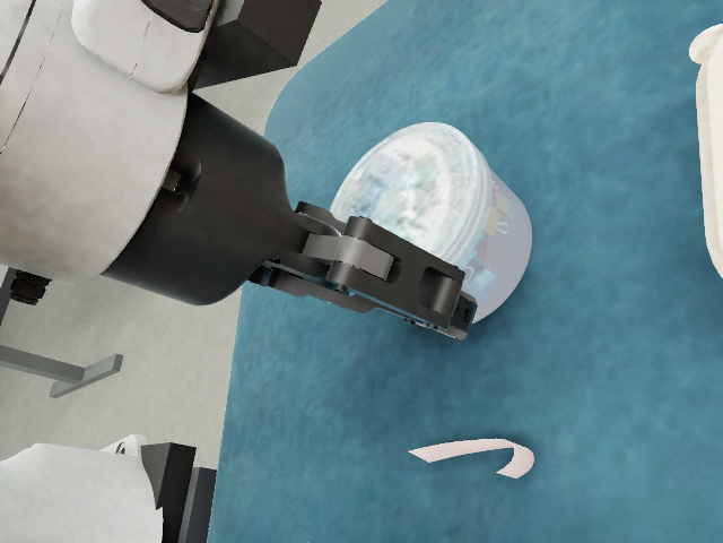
- What's the camera's distance to the pink strip at 520,455? Report lengths in cm. Answer in JSON.
- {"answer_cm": 24.3}
- Where along the depth axis is the point at 59,157, counting from the camera? Report lengths in cm. Answer in JSON.
- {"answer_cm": 14.4}
- How far would I have to move to get from the point at 209,199 to the pink strip at 520,455 in a straight line? Report lengths in cm. Answer in JSON.
- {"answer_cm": 17.4}
- Give me the depth of the point at 57,55. Report lengths in cm. Answer in JSON.
- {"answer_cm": 14.1}
